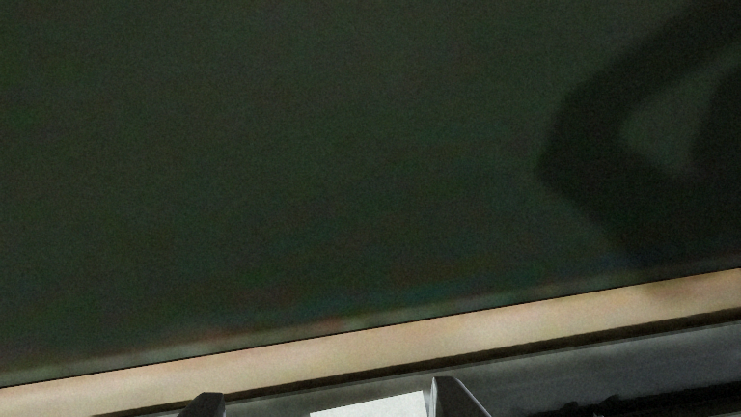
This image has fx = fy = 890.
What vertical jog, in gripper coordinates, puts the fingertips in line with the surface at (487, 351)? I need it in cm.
It's 3.3 cm down.

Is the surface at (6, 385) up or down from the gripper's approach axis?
Move the gripper down.

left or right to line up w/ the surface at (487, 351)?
Pretty sure it's right.

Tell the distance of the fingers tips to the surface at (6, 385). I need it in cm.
It measures 9.2 cm.

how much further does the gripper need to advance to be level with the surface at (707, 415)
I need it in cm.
The surface at (707, 415): 4.2 cm.

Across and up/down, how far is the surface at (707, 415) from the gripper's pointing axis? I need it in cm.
Move 7.1 cm right and 3.8 cm down.

